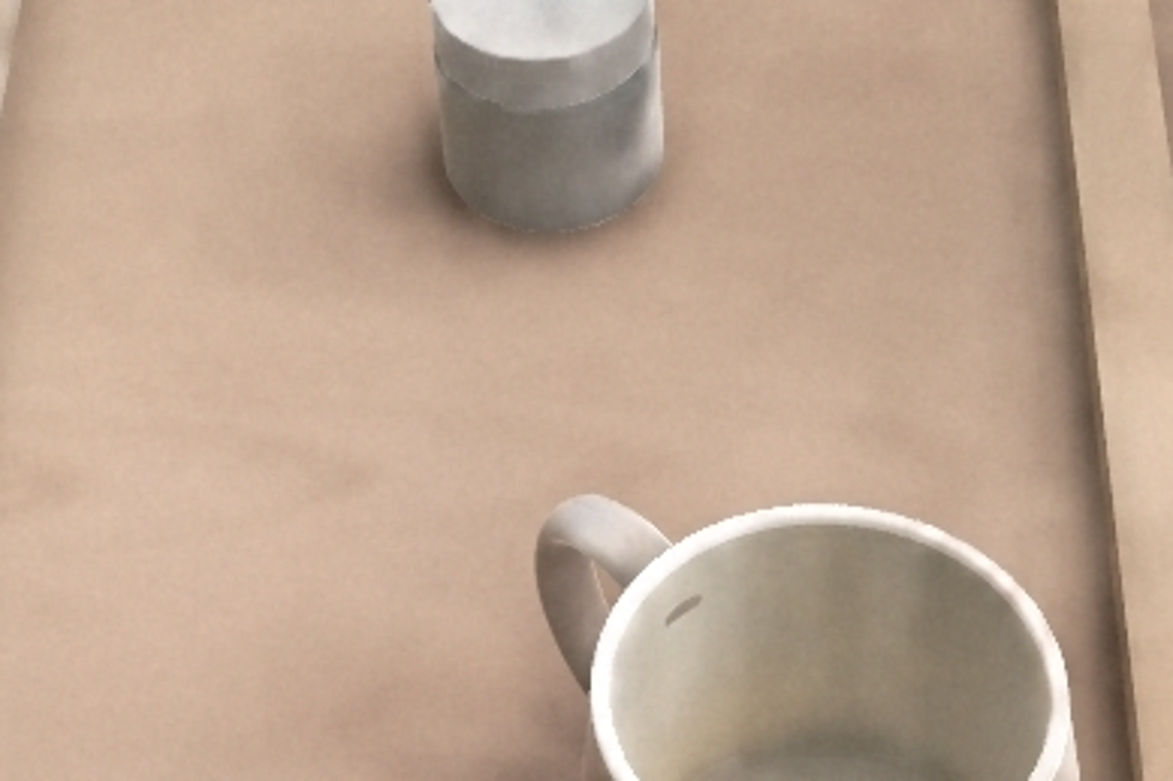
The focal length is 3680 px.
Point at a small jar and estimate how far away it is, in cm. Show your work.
Position in the image: (520, 191)
Endpoints: (443, 148), (663, 121)
Span in pixels = √((663 - 443)² + (148 - 121)²) = 222 px
Actual span ≈ 5.0 cm
Depth = focal length · actual span / span in pixels = 3680 · 5.0 / 222 = 82.9 cm
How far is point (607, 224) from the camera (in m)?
0.838
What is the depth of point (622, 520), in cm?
68.0
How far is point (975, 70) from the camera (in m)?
0.862
